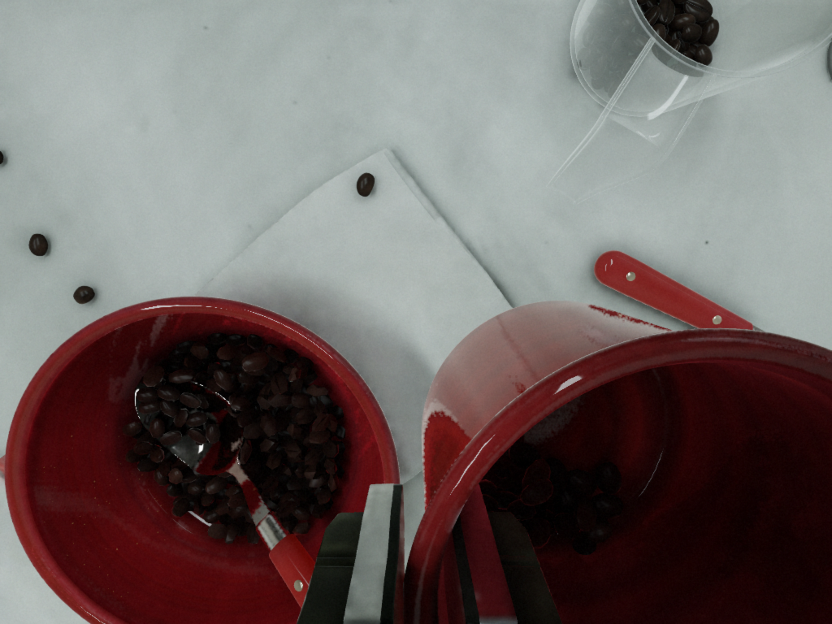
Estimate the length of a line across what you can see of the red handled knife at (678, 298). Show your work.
Real span ≈ 1.6 cm
Edge pixels: (670, 315), (685, 286)
Span in pixels = √((685 - 670)² + (315 - 286)²) = 33 px
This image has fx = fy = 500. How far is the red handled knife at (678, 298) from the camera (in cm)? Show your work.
Distance = focal length · real span / span in pixels = 500 · 1.6 / 33 = 24.2 cm
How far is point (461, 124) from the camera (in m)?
0.25
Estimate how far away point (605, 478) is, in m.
0.15
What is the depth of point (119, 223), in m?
0.25
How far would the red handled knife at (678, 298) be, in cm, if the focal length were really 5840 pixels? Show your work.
Distance = focal length · real span / span in pixels = 5840 · 1.6 / 33 = 283.2 cm
